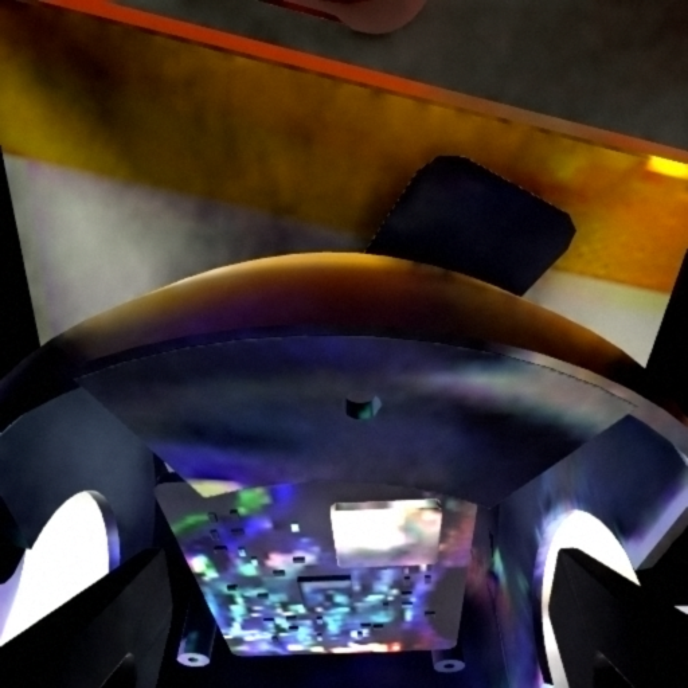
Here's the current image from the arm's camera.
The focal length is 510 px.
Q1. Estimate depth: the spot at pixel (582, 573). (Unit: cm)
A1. 7.4 cm.

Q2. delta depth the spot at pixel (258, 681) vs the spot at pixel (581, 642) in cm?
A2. 3.3 cm.

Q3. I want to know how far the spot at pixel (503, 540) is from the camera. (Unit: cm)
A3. 10.5 cm.

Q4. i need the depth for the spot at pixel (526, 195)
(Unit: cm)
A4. 6.9 cm.

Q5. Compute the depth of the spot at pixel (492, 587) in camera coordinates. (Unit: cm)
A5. 10.7 cm.

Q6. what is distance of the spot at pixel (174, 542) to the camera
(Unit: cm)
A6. 10.8 cm.

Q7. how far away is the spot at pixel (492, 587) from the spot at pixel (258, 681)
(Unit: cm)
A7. 5.3 cm.

